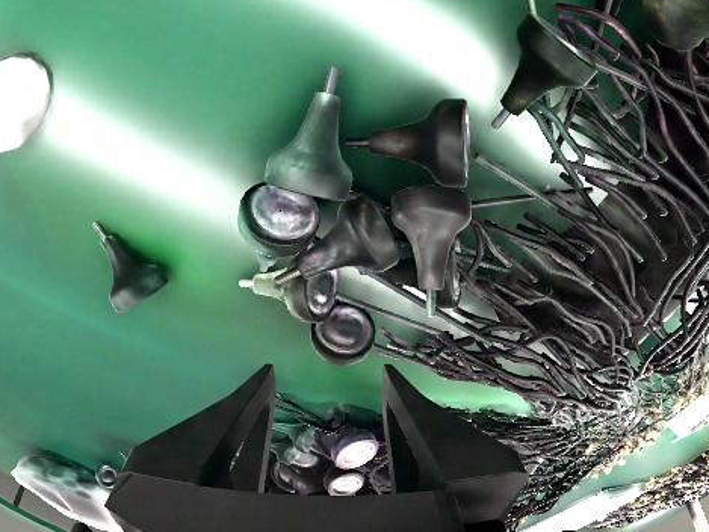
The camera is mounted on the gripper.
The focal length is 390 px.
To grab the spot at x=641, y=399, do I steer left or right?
right

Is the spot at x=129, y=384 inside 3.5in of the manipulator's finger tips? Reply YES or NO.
NO

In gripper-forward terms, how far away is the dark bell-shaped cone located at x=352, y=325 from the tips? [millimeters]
16mm

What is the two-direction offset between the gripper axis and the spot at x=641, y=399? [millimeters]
248mm right; 97mm down

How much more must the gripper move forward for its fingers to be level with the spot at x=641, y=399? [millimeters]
46mm

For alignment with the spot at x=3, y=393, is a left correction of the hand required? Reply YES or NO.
YES

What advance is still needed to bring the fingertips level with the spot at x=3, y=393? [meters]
0.066m

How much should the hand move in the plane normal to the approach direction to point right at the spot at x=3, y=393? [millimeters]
312mm left; 123mm down

